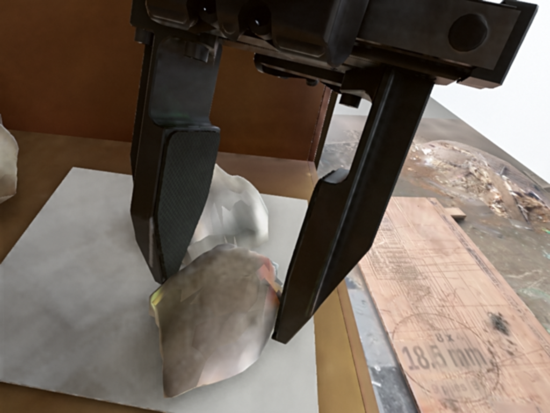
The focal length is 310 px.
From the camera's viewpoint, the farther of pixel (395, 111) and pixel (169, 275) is pixel (169, 275).
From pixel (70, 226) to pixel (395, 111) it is 15.6 cm.
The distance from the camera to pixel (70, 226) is 15.3 cm.
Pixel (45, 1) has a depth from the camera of 17.3 cm.
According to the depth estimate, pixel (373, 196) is 7.0 cm from the camera.
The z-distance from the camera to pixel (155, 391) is 10.3 cm.
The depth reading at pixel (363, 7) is 5.1 cm.
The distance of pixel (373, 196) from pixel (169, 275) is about 6.9 cm.
